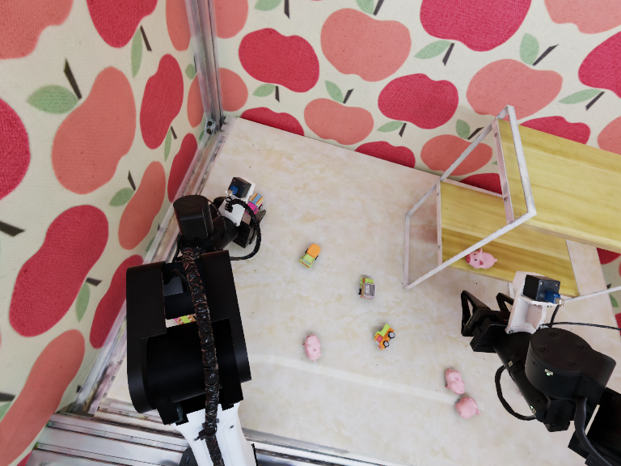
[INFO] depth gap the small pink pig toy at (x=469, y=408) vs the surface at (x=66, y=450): 4 in.
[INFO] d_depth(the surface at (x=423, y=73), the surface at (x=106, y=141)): 9 in.
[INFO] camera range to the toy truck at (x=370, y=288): 25 in.
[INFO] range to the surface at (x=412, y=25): 23 in.
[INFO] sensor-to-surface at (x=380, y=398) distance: 23 in.
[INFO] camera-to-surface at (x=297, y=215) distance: 29 in.
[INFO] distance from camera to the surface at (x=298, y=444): 21 in.
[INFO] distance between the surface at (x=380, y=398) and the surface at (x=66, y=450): 21 in.
